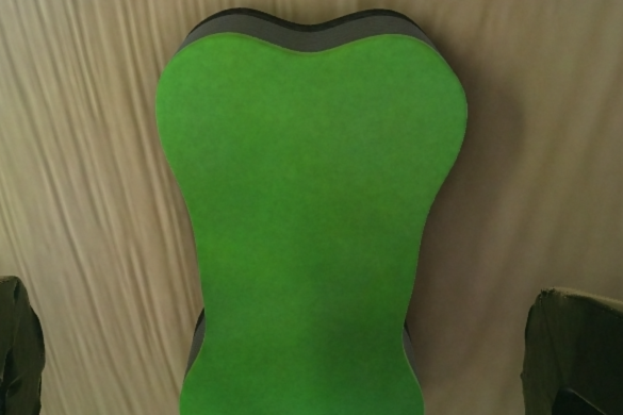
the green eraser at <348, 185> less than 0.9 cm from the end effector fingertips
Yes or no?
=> No
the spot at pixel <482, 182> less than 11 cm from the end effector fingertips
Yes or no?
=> Yes
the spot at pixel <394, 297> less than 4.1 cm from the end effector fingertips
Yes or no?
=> Yes
